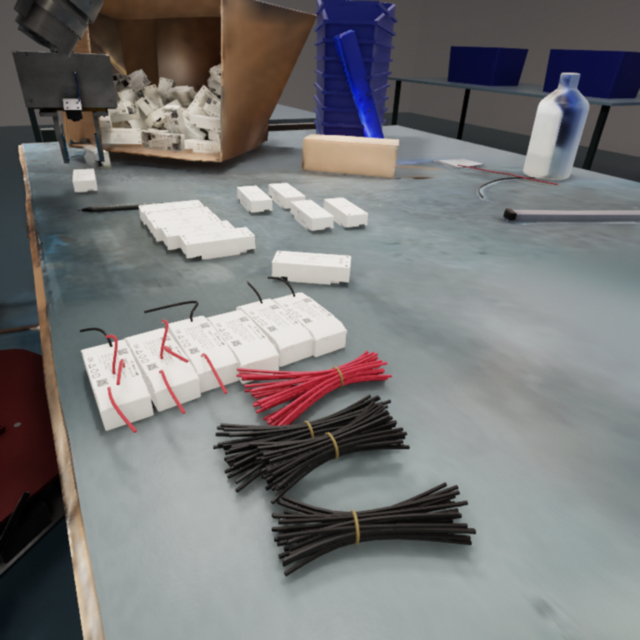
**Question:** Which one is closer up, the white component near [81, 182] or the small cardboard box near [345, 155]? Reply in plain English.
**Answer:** That's the white component.

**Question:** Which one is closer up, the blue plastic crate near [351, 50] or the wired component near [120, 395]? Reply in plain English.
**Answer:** That's the wired component.

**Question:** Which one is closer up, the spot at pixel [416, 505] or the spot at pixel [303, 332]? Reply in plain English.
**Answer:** That's the spot at pixel [416, 505].

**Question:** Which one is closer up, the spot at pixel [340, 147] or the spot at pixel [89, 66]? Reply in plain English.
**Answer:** That's the spot at pixel [89, 66].

